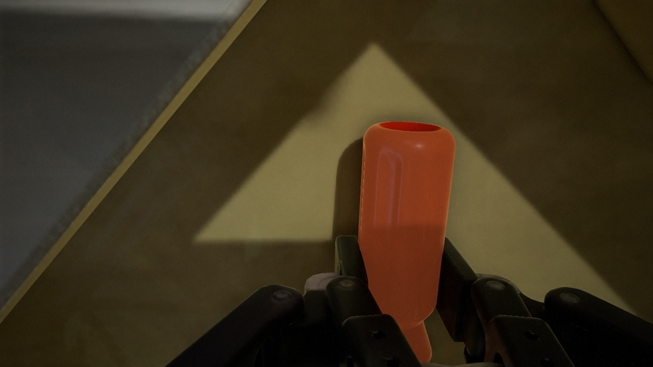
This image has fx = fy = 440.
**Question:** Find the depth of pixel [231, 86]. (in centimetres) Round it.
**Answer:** Maybe 16 cm.

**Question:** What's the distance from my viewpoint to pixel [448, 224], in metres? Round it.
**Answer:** Looks like 0.19 m.

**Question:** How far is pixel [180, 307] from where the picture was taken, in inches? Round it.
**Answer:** Pixel [180, 307] sits about 7 in away.

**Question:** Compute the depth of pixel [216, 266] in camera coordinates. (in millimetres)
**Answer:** About 183 mm from the camera.

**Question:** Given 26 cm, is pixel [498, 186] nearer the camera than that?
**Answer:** Yes.

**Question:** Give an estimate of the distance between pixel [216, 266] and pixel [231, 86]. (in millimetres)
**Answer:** Best guess: 74 mm.

